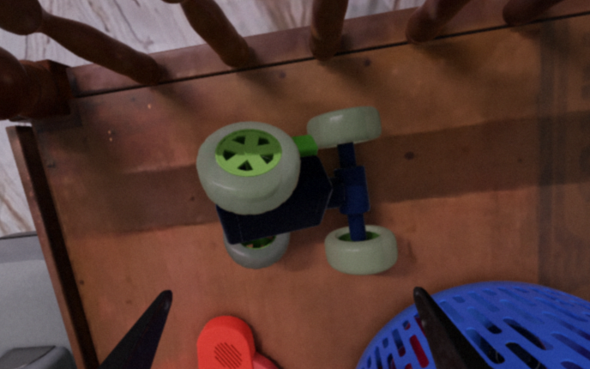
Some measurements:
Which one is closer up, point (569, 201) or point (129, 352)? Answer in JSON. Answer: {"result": "point (129, 352)"}
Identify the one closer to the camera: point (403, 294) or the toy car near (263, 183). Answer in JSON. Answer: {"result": "toy car near (263, 183)"}
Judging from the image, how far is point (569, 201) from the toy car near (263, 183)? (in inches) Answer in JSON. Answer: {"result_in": 14.4}
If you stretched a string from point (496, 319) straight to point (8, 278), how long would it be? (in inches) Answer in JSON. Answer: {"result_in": 32.1}
